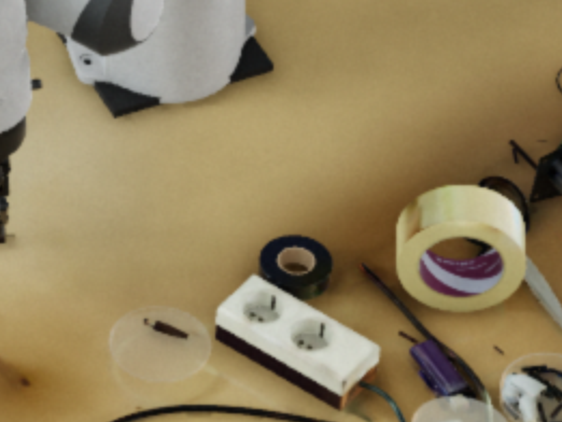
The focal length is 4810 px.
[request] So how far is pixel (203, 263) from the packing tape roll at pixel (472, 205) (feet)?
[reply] 0.9 feet.
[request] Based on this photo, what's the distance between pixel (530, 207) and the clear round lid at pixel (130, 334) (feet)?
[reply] 1.4 feet.
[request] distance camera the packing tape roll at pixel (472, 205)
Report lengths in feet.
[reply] 14.3 feet.
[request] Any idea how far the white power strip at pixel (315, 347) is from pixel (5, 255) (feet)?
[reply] 1.0 feet.
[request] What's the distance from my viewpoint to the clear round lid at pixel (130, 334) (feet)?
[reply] 14.4 feet.
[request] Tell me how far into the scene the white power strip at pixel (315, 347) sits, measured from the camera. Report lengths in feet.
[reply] 14.3 feet.
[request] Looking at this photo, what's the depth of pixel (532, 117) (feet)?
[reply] 15.2 feet.
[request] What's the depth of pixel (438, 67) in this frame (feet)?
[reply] 15.3 feet.
